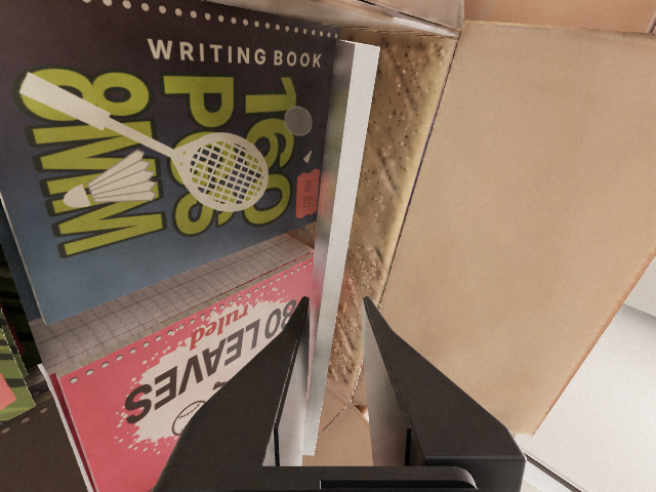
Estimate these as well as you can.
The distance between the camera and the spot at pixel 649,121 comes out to 21 centimeters.
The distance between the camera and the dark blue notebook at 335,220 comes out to 9 centimeters.
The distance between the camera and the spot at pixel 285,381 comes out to 9 centimeters.
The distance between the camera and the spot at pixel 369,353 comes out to 13 centimeters.
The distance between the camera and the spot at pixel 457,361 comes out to 32 centimeters.
